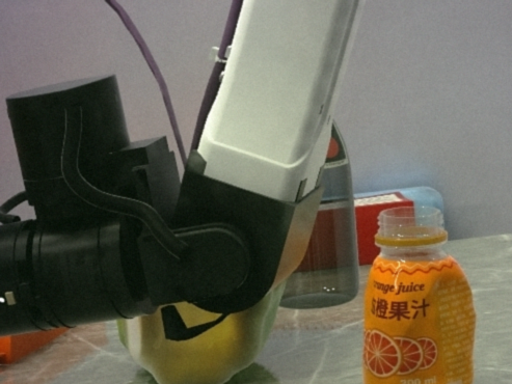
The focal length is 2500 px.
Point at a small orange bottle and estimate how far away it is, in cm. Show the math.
Location: (405, 374)
Endpoints: (364, 310), (475, 313)
Span in the image = sqrt((475 - 364)^2 + (313 - 310)^2) = 111 px
Real span ≈ 6.3 cm
Depth = focal length * real span / span in the image = 2500 * 6.3 / 111 = 141.9 cm
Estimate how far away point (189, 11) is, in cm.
189.7
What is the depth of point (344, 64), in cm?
121.5
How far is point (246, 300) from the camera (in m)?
1.214
